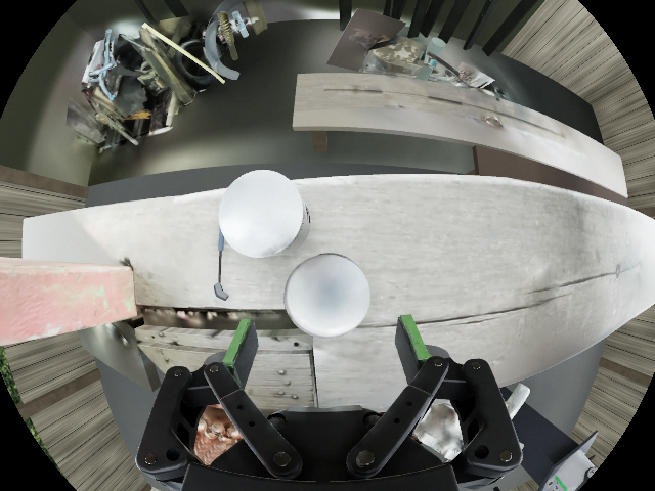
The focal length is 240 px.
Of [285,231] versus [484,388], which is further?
[285,231]

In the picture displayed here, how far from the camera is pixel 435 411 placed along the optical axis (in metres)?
0.421

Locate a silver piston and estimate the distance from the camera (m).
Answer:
(261, 219), 0.173 m

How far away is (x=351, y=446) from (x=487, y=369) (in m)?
0.069

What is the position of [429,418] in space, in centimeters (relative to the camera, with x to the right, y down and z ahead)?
(23.2, 39.6, 41.8)

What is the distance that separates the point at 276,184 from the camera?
6.96 inches

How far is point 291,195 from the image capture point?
177mm

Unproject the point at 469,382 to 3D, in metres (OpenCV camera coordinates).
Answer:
(0.063, 0.060, 0.082)

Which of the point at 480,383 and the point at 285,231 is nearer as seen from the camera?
the point at 480,383

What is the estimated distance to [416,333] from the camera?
0.389ft

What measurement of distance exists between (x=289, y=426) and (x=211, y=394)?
1.82 inches

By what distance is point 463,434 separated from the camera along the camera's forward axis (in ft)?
0.243

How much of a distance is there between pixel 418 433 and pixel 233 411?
1.825 ft

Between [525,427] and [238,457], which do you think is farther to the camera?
[525,427]

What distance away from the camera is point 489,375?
0.080 m

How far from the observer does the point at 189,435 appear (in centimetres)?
7.4

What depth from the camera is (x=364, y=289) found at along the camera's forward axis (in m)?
0.181

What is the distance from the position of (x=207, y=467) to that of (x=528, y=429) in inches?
42.62
